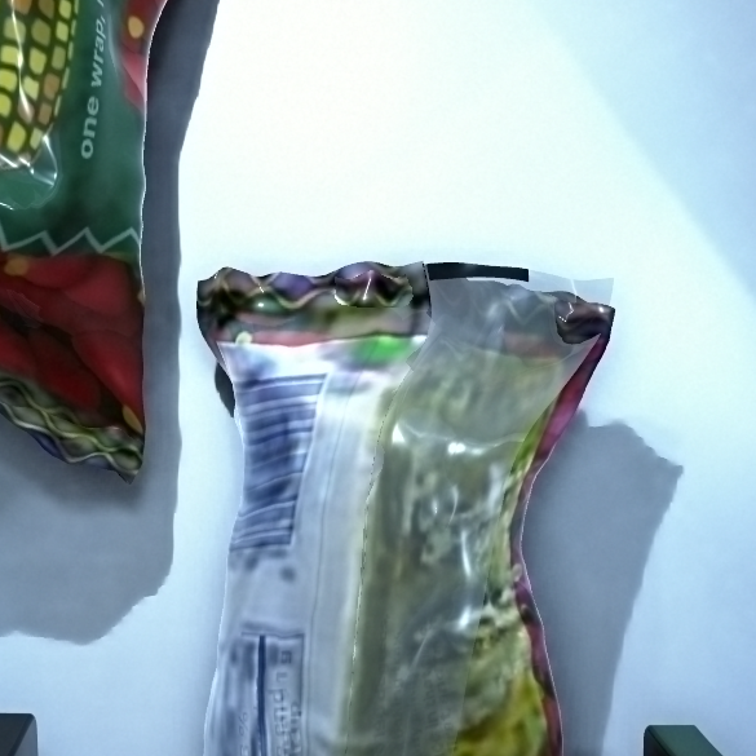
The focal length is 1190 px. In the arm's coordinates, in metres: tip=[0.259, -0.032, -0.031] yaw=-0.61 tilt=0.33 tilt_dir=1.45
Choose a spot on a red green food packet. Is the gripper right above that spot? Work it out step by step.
Red green food packet: pixel (29, 273)
Where the gripper would land: (346, 739)
Error right in the image ≈ -0.049 m
Error up in the image ≈ 0.073 m
Image right, in the arm's axes = (cos(yaw), sin(yaw)) = (cos(-0.61), sin(-0.61)) = (0.820, -0.573)
Image up, in the arm's axes = (-sin(yaw), cos(yaw)) = (0.573, 0.820)
Move = error right × image right + error up × image up = -0.049 × (0.820, -0.573) + 0.073 × (0.573, 0.820) = (0.002, 0.088) m
Goal = tip + move = (0.259, -0.032) + (0.002, 0.088) = (0.261, 0.056) m
Distance to move = √(0.002² + 0.088²) = 0.088 m
Lined up (within 0.02 m)? 0.088 ≥ 0.02, so no
